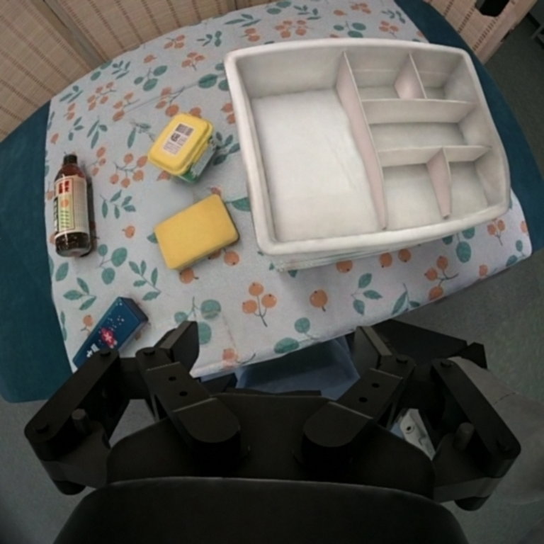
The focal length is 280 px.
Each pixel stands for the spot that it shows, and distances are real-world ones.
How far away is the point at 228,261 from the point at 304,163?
228 millimetres

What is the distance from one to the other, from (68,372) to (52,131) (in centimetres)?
54.2

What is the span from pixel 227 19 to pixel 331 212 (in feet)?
1.948

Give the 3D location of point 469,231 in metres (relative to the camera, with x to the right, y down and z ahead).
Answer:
(0.334, -0.069, 0.381)

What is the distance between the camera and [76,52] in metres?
0.513

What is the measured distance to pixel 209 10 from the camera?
0.548 m

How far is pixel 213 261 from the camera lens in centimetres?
40.3

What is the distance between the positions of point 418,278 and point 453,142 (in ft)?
0.767

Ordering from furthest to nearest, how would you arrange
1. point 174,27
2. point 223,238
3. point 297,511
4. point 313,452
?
point 174,27
point 223,238
point 313,452
point 297,511

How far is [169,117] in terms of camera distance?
42.4 cm

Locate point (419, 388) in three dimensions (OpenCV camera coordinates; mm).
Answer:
(58, 46, 91)

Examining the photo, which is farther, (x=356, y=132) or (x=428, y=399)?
(x=356, y=132)

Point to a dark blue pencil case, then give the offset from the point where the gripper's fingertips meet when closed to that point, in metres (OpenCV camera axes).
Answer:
(144,321), offset (-0.197, 0.039, 0.237)

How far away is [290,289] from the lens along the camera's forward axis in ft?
1.293

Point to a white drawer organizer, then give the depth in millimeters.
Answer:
(352, 107), 185 millimeters

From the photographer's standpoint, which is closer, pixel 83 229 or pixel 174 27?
pixel 83 229

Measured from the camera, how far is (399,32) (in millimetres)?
411

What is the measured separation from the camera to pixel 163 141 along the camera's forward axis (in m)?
0.342

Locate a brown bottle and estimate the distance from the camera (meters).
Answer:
(72, 192), 0.371 meters

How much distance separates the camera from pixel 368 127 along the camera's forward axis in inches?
6.69

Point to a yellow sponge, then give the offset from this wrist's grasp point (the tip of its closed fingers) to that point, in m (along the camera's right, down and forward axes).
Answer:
[196,238], offset (-0.108, -0.083, 0.223)
